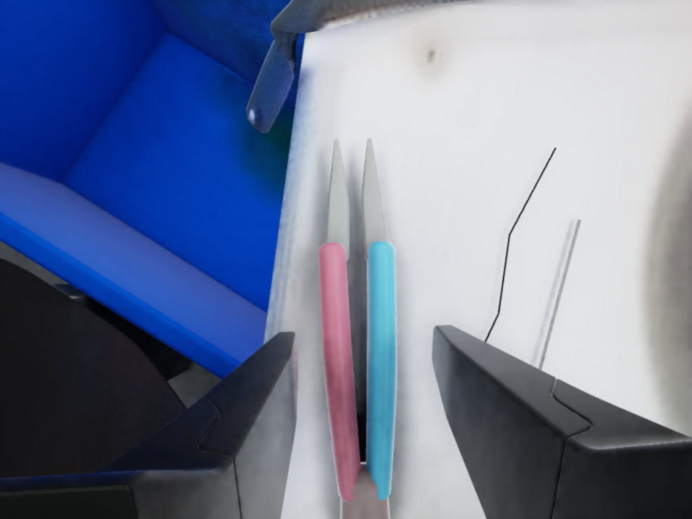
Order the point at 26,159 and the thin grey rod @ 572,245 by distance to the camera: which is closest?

It looks like the thin grey rod @ 572,245 is nearer.

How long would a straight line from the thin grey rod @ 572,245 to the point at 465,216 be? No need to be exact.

Somewhere around 3 cm.

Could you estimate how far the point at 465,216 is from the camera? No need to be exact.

Depth: 13 cm.

